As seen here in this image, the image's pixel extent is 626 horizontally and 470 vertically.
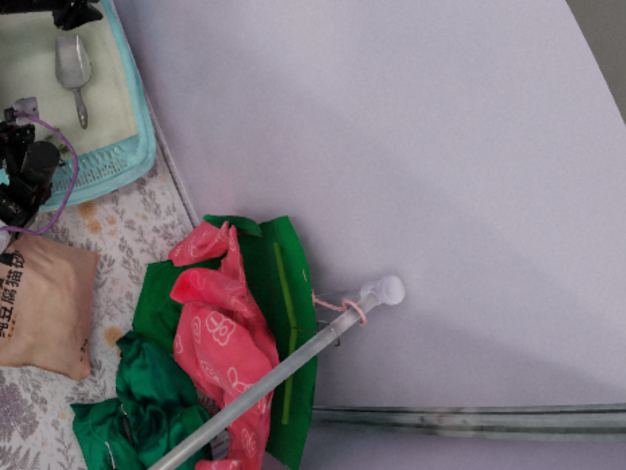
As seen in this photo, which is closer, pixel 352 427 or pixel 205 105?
pixel 352 427

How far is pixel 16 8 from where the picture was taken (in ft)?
2.712

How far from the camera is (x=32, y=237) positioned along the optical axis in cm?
98.8

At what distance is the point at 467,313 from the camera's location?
641 millimetres

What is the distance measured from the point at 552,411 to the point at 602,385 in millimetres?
75

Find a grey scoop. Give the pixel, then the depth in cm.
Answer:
[76, 69], 117.4 cm

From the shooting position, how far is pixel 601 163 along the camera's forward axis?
1.439 ft

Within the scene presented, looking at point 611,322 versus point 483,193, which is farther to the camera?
point 483,193

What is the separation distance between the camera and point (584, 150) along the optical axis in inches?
17.63

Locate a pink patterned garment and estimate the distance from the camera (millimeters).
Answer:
(213, 330), 793 millimeters

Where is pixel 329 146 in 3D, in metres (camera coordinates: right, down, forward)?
(0.020, -0.117, 0.756)

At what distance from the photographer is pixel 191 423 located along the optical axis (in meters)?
0.962

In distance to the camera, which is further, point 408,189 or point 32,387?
point 32,387

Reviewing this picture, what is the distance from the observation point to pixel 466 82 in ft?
1.746

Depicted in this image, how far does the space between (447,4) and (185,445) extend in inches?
20.51

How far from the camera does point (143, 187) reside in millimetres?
1191

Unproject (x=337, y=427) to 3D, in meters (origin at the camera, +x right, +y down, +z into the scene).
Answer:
(0.039, 0.338, 0.974)

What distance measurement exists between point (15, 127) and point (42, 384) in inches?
18.80

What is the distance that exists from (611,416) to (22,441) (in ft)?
3.265
